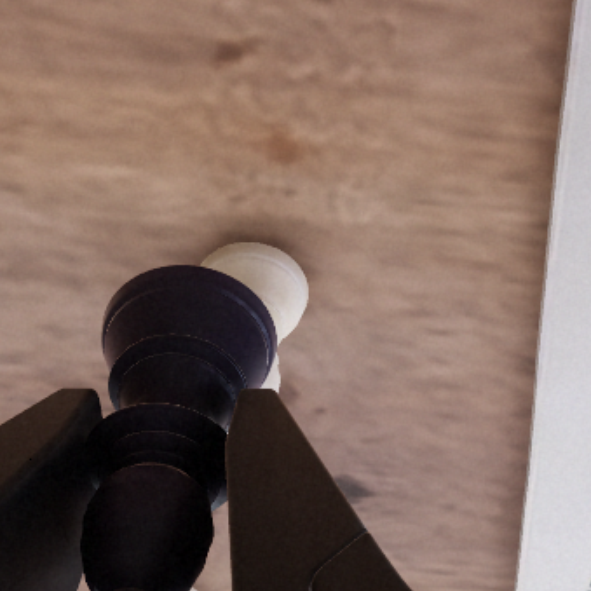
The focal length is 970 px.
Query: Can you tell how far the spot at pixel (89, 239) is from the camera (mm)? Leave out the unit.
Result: 166
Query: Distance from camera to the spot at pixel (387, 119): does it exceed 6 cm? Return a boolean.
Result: True
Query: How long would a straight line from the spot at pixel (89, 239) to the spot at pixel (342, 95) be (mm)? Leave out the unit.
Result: 50
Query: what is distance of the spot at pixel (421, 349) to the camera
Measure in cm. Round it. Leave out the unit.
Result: 18
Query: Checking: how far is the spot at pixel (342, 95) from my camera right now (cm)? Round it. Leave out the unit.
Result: 15
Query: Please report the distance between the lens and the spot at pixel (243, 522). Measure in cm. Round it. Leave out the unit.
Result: 8
